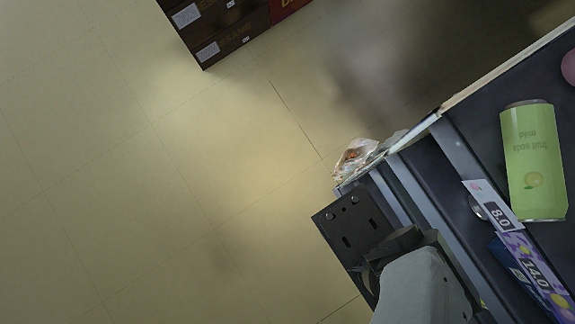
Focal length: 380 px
Operator: I need to know which is nearer the camera, the snack packet at <350, 155> or the tall light green can at <527, 196>.
A. the tall light green can
B. the snack packet
Robot: A
Operator: Who is nearer to the camera, pixel <509, 127> or the dark brown box at <240, 30>?
A. the dark brown box at <240, 30>
B. pixel <509, 127>
Robot: B
Operator: does pixel <433, 319> sit closer to the lens than pixel <255, 14> does
A. Yes
B. No
Robot: A
Operator: Is pixel <395, 237> or is pixel <507, 129> the farther one from the camera?
A. pixel <395, 237>
B. pixel <507, 129>
Robot: B
Operator: how far past pixel <547, 204> is pixel <178, 8>, depth-wise
A. 62.8 cm
B. 175.9 cm
C. 105.1 cm
Robot: C
